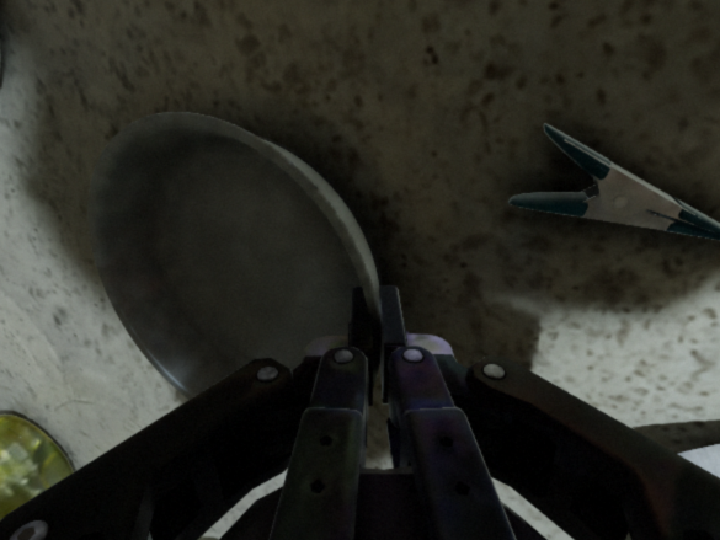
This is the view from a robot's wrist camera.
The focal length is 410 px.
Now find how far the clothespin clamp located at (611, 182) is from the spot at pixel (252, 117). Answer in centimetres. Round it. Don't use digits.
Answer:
twelve centimetres
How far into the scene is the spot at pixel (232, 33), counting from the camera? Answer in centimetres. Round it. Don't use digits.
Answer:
fourteen centimetres
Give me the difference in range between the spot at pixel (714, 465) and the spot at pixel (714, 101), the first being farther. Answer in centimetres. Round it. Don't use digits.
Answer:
two centimetres
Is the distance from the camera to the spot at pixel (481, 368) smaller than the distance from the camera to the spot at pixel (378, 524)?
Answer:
no
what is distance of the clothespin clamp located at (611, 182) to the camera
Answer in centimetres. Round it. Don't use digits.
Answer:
eleven centimetres
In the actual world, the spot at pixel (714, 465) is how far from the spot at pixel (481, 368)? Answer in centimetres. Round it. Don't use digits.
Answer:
nine centimetres
